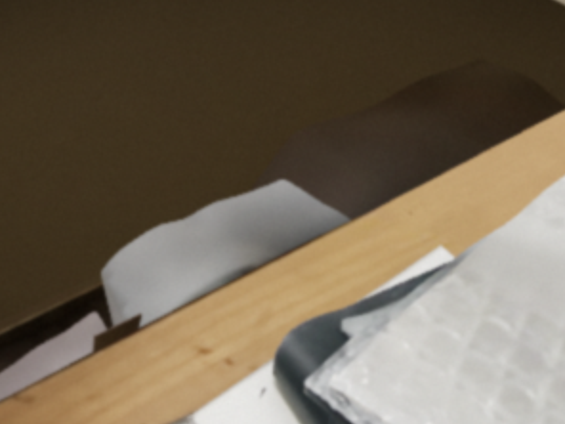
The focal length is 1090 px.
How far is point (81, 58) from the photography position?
188.0 cm

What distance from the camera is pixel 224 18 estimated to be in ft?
6.46

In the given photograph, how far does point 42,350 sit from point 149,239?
0.13 meters

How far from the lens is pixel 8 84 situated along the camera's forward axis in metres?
1.82

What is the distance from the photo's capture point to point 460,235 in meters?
0.36

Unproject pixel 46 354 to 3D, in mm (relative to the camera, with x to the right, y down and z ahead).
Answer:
(-192, 116, 910)

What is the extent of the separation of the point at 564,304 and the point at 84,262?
1.26 metres

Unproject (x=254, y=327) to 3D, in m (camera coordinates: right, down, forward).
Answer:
(-0.008, 0.035, 0.331)

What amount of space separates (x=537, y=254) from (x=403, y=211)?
11.9 centimetres

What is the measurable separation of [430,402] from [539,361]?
2.5 centimetres

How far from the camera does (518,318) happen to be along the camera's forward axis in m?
0.24

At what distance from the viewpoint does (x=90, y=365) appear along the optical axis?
12.71 inches

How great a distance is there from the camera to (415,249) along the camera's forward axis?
35.6cm

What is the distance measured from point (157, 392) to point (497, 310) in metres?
0.11

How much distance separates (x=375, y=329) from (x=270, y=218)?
0.70 metres

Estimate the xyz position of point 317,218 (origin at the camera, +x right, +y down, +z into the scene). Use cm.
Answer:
(3.1, 0.6, 95.2)

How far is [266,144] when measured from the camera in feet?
5.42

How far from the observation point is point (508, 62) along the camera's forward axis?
1.80 meters
